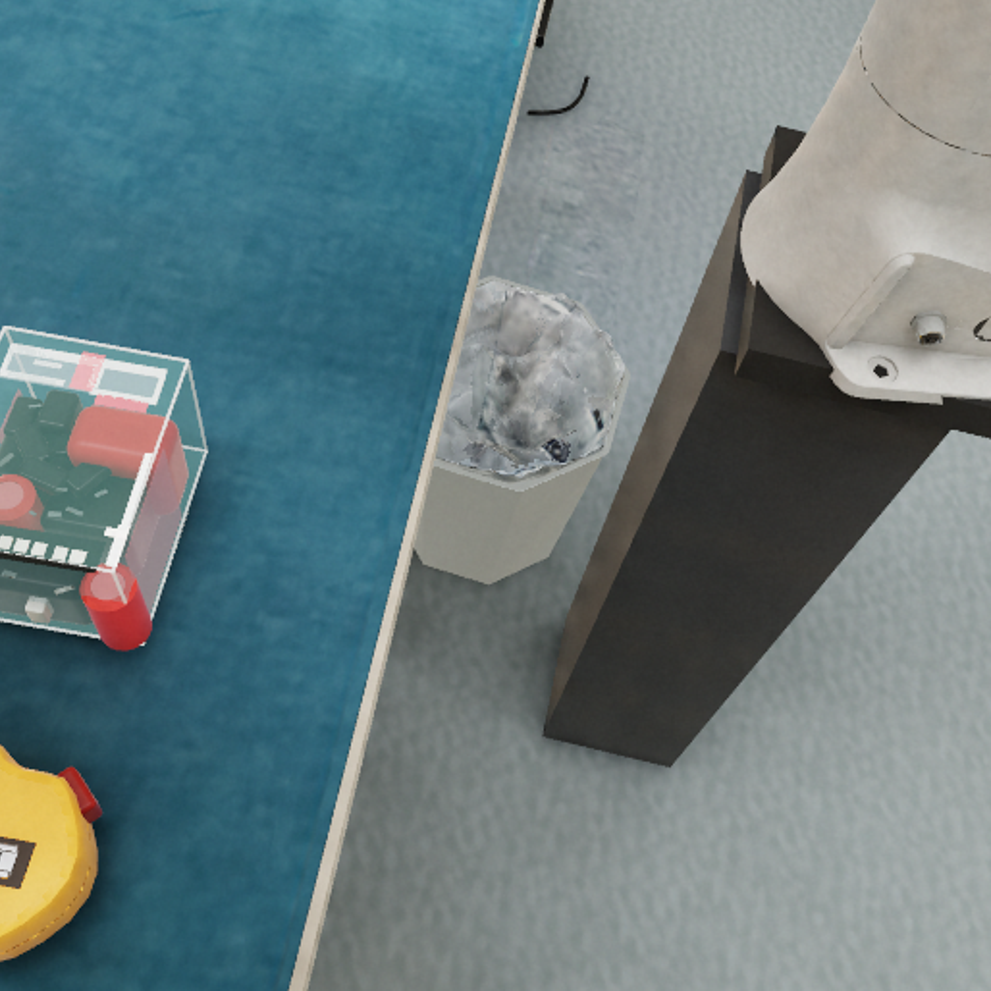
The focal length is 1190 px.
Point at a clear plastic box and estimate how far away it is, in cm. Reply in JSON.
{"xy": [93, 467], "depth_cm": 47.7}
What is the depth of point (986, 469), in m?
1.516
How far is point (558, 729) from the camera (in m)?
1.231
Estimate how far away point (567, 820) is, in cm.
122.0
